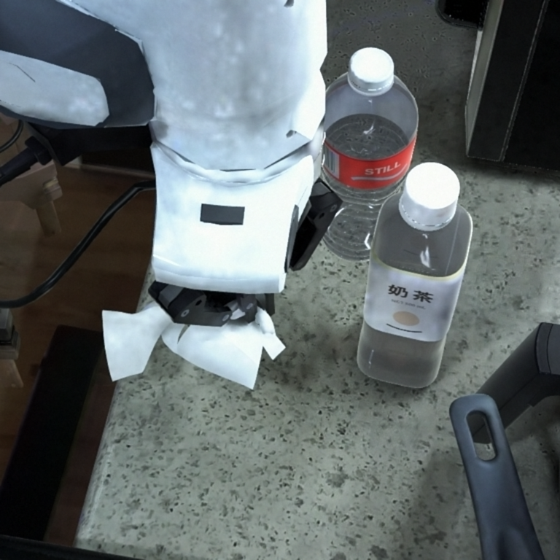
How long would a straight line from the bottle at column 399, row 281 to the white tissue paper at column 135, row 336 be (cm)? ~19.3 centimeters
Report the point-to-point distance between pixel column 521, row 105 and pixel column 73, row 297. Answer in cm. ~114.4 centimeters
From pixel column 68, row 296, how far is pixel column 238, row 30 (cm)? ~141.8 centimeters
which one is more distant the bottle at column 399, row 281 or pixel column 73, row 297 Pixel column 73, row 297
